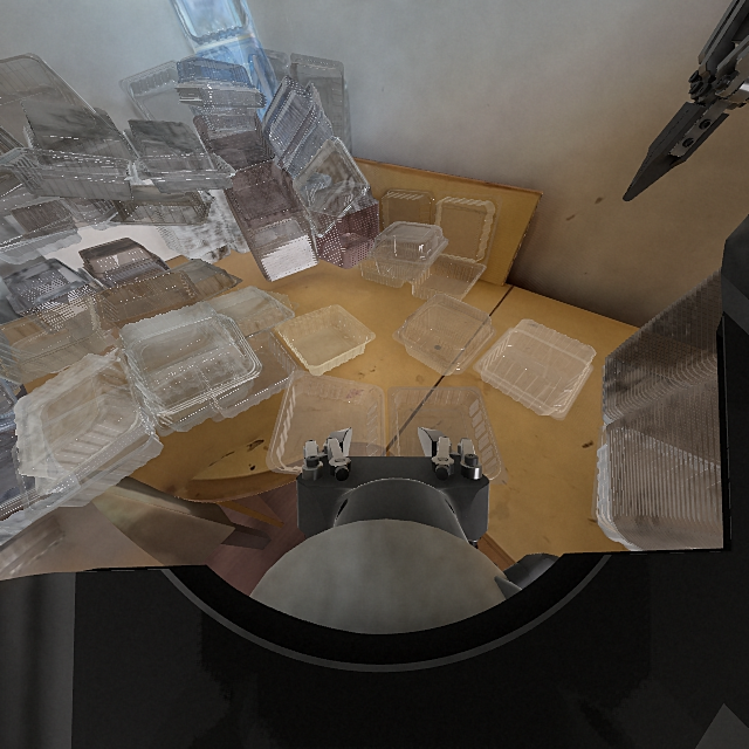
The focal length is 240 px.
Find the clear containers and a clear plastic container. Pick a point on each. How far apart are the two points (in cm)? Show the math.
Clear containers: pixel (62, 180), depth ≈ 26.5 cm
Clear plastic container: pixel (549, 375), depth ≈ 25.2 cm
Gap in the image plane ≈ 55.8 cm
Depth gap = 26.5 − 25.2 = 1.3 cm
Distance = √(gap in the image plane² + depth gap²) = √(55.8² + 1.3²) = 55.8 cm
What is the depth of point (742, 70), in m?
0.150
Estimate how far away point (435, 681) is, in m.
0.011
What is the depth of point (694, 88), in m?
0.175
